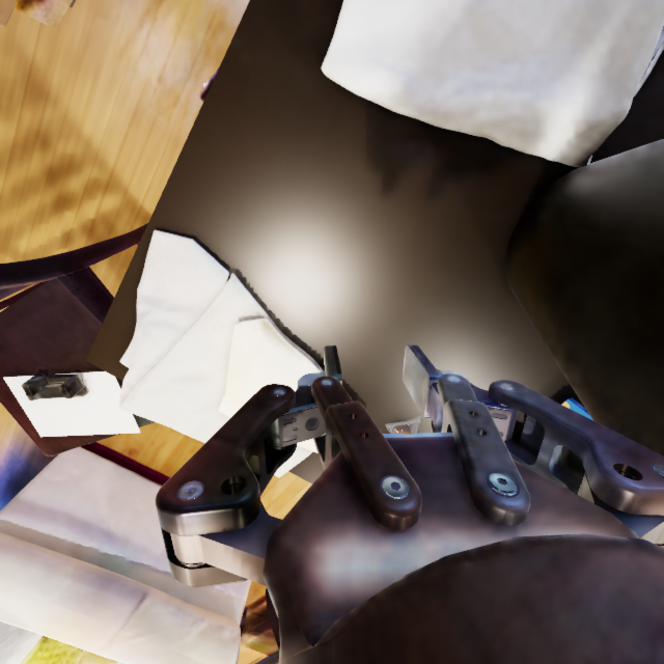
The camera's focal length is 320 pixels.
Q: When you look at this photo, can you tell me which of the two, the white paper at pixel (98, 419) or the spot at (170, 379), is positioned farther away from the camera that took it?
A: The white paper at pixel (98, 419).
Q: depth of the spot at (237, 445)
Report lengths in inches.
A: 3.5 in.
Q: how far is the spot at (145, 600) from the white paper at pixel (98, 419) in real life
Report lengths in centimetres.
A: 84.6 cm.
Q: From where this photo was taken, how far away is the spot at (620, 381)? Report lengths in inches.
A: 6.0 in.
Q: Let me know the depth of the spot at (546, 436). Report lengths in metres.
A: 0.107 m.
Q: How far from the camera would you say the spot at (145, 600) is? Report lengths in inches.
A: 47.5 in.
